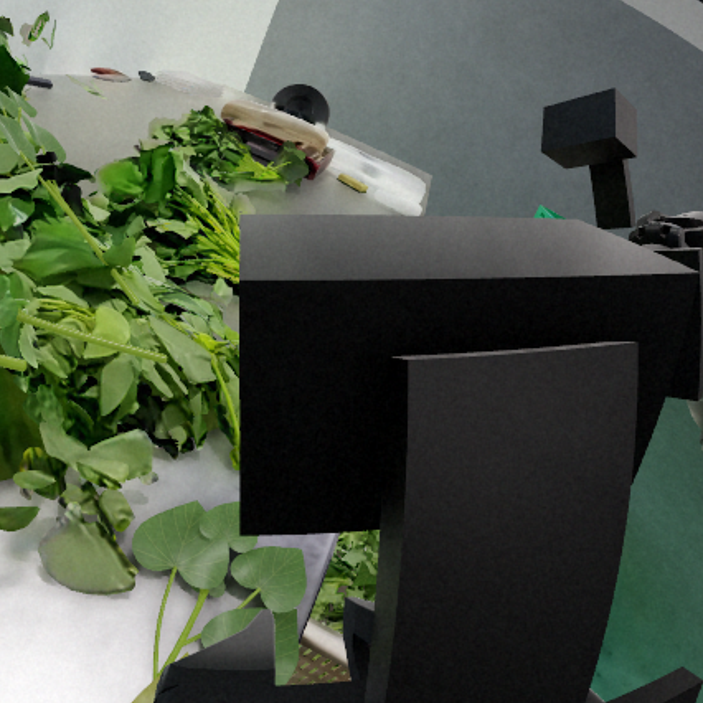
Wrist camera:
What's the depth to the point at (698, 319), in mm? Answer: 197 millimeters
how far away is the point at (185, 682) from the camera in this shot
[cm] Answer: 7.5 centimeters
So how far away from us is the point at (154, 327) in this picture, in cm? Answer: 38.9 centimeters
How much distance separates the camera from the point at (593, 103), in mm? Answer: 206 millimeters
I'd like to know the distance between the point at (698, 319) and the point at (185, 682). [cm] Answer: 22.2 centimeters
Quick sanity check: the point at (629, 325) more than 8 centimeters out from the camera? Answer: no
